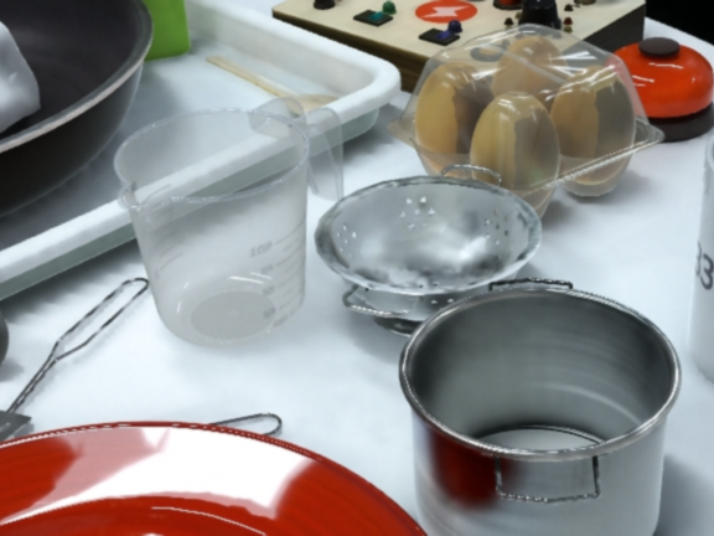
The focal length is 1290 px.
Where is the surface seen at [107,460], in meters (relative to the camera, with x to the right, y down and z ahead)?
(-0.094, 0.072, 0.487)

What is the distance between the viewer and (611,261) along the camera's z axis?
0.615 m

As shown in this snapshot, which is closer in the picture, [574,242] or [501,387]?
[501,387]

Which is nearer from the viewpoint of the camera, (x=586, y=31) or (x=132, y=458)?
(x=132, y=458)

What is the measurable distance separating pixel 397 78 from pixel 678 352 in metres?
0.255

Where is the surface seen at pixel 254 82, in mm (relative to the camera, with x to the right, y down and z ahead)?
(-63, -113, 792)

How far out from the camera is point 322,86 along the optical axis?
2.555 feet

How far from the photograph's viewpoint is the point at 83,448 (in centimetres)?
49.1

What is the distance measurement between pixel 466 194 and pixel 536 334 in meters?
0.132

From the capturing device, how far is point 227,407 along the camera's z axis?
539 millimetres

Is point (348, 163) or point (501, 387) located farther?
point (348, 163)

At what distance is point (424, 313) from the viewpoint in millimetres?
548

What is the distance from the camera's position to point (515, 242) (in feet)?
1.920

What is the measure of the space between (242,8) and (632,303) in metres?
0.368

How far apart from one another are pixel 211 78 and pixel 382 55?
0.356 ft

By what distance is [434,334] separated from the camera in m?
0.470

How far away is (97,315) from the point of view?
1.975 ft
